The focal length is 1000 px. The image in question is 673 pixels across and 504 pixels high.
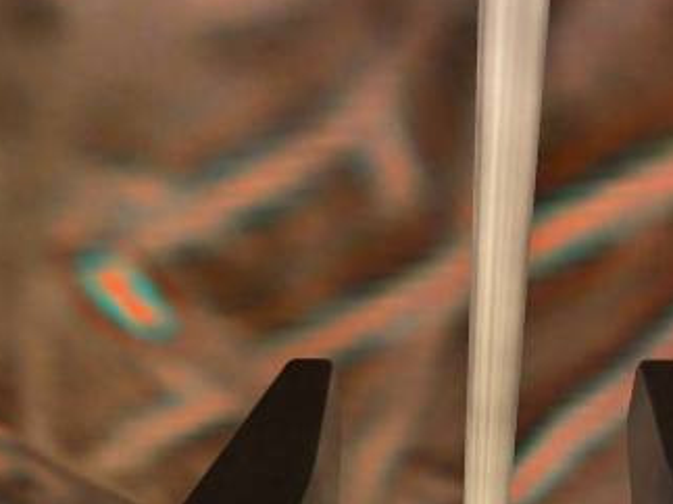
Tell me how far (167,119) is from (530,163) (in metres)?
0.029

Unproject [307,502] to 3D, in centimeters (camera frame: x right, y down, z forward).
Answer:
(-0.2, 1.9, 7.6)

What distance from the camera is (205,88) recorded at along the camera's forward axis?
0.081m

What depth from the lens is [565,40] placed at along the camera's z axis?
0.074 meters

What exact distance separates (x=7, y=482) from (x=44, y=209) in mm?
45

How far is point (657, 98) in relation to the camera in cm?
7.6

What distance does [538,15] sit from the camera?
7.1 centimetres

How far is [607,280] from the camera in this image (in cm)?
8.8

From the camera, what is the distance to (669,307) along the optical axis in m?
0.090

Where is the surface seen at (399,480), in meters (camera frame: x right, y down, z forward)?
(0.007, 0.026, 0.113)

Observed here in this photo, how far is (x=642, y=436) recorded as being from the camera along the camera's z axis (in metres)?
0.085

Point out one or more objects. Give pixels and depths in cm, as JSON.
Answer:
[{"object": "thin wooden stick", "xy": [515, 40], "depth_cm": 7.2}]

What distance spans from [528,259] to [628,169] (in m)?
0.012

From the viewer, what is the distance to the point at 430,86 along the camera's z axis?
0.255ft
